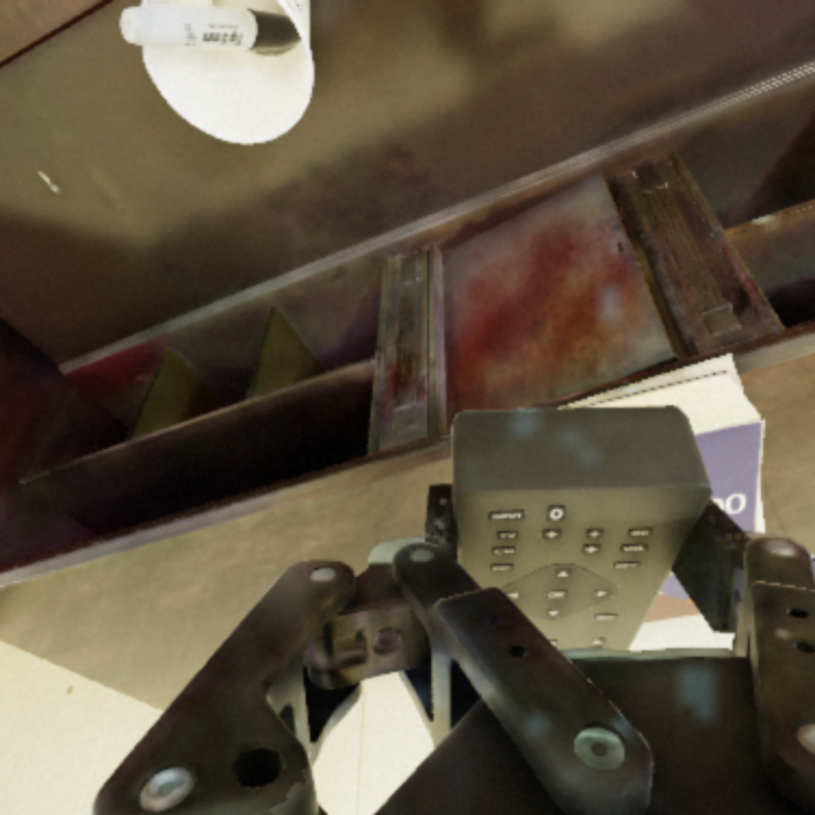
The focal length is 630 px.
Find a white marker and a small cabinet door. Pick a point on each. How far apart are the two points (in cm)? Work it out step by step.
White marker: at (183, 24), depth ≈ 32.8 cm
Small cabinet door: at (566, 328), depth ≈ 40.7 cm
Offset across the image ≈ 25.9 cm
Depth offset = 40.7 - 32.8 = 7.9 cm
Distance = √(offset across the image² + depth offset²) = √(25.9² + 7.9²) = 27.1 cm
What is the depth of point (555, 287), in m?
0.438
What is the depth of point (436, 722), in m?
0.106
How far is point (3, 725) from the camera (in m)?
0.787
